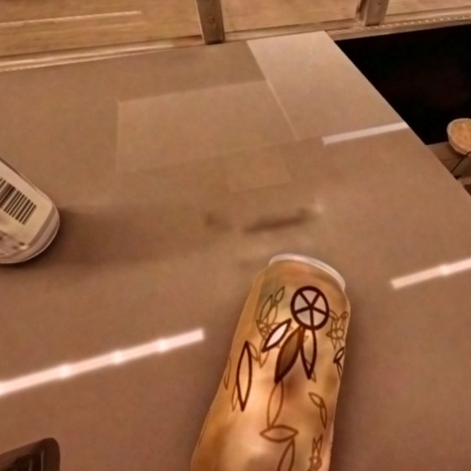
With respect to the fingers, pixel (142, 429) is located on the left.
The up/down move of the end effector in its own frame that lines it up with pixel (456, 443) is 2.0in down.
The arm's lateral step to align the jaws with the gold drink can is 0.3in to the left.
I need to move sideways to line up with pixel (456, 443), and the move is 4.2in to the right.
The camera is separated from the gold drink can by 4.3in.
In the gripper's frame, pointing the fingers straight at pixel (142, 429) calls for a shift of 3.3in to the left and 1.7in down.
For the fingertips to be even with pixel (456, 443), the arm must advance 2.8in.
